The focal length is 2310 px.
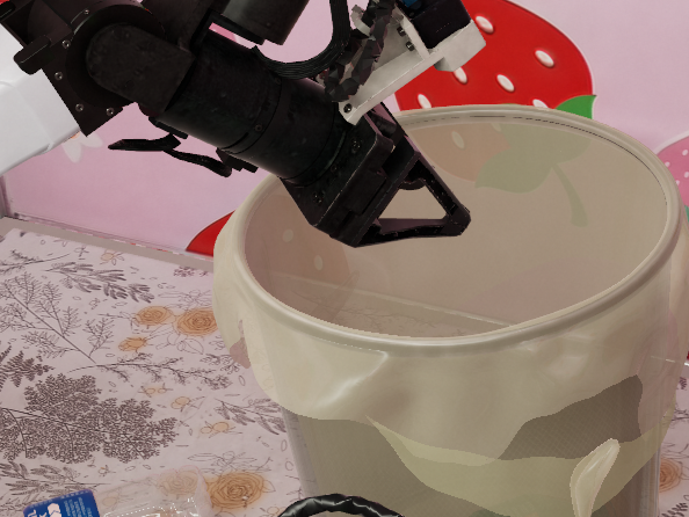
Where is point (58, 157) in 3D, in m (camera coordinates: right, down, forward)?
(-0.242, -0.086, 1.957)

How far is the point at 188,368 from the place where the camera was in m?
1.759

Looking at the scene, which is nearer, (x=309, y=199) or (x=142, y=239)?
(x=309, y=199)

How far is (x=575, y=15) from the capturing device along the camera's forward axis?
5.313 feet

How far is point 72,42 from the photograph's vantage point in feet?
3.839

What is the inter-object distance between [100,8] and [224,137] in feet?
0.380

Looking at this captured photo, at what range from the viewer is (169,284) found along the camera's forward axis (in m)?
1.862

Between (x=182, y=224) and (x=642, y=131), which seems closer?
(x=642, y=131)

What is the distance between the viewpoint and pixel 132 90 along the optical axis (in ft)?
3.914

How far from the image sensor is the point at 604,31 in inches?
63.54

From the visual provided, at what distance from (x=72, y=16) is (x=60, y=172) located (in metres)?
0.796

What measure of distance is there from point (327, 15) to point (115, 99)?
556 millimetres

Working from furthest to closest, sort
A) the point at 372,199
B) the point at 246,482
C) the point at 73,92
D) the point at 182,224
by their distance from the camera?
the point at 182,224 → the point at 246,482 → the point at 372,199 → the point at 73,92

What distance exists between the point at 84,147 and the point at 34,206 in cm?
9.8

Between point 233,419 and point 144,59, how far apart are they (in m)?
0.555

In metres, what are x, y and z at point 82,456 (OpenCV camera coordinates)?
(-0.190, 0.144, 1.680)

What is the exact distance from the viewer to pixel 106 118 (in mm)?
1199

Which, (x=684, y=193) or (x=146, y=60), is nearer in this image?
(x=146, y=60)

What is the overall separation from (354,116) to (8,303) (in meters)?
0.667

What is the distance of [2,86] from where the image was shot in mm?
1167

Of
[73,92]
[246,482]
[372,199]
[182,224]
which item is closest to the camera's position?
[73,92]

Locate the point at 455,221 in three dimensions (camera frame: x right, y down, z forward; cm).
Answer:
(6.4, -2.1, 132.9)

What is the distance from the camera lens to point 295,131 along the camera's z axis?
4.134 ft
